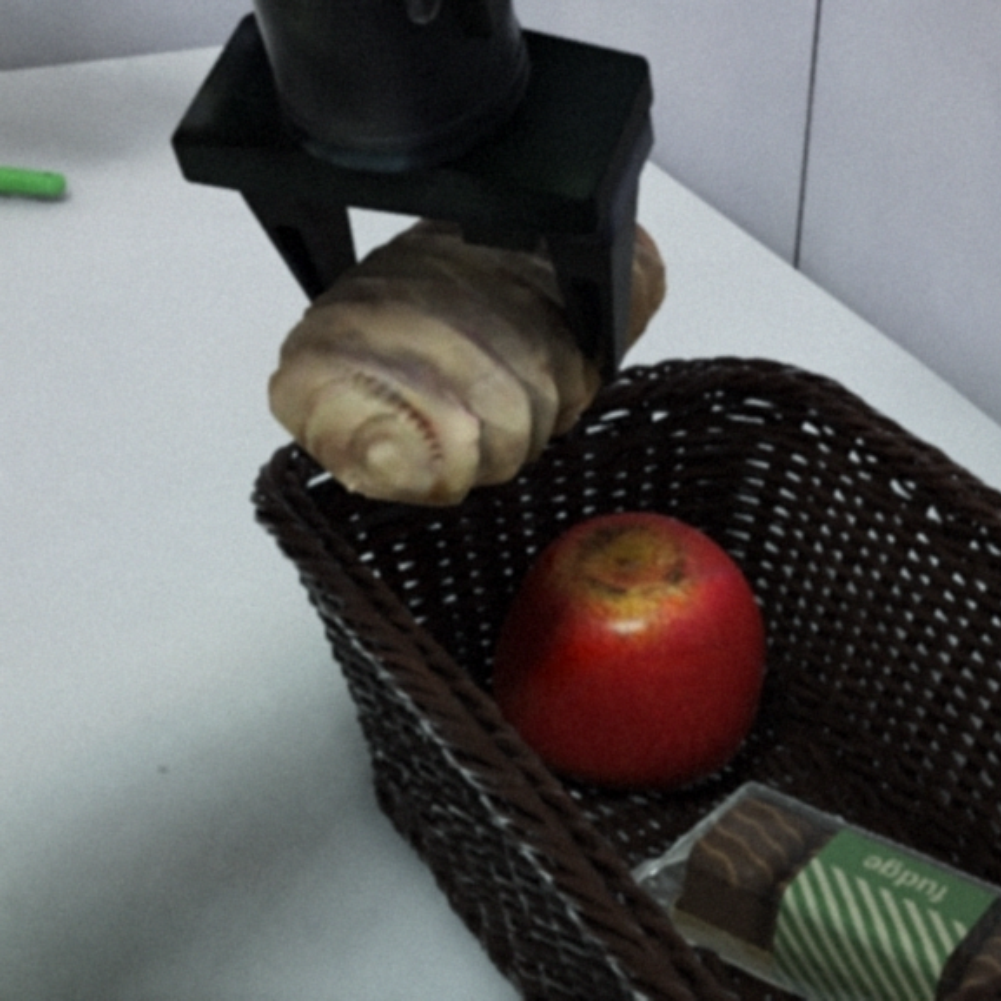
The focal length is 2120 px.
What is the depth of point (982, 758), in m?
0.597
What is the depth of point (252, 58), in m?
0.522
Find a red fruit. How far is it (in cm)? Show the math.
Pixel: (619, 702)
Edge pixels: (599, 786), (666, 518)
Apparent size = sqrt((666 - 599)**2 + (786 - 518)**2) = 276 px
Physical size ~ 8.1 cm
Distance = focal length * physical size / apparent size = 2120 * 8.1 / 276 = 62.2 cm
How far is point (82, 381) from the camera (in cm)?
86.8
